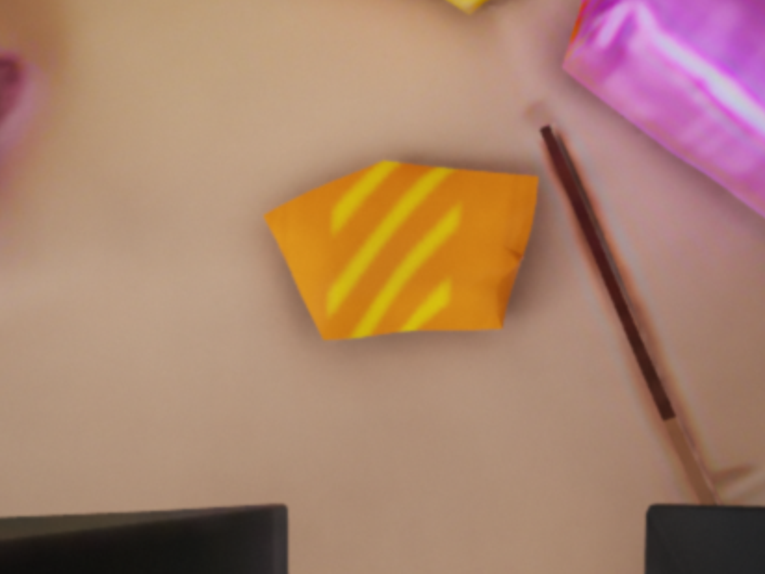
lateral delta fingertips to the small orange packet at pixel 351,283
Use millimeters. Close to 13 millimeters to the left.
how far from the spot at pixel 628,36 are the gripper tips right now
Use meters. Distance is 0.097 meters.
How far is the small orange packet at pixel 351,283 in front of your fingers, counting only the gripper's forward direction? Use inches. Still 2.0 inches.
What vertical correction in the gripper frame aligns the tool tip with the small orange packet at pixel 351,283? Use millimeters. The gripper should go 28 millimeters up.
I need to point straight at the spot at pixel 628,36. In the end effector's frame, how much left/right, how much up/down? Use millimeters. Move the gripper 38 millimeters to the right and 74 millimeters up.
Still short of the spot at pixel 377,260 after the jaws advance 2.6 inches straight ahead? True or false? False
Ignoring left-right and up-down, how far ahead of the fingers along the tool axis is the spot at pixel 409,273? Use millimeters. Close to 52 millimeters.
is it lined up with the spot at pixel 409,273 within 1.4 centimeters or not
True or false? False
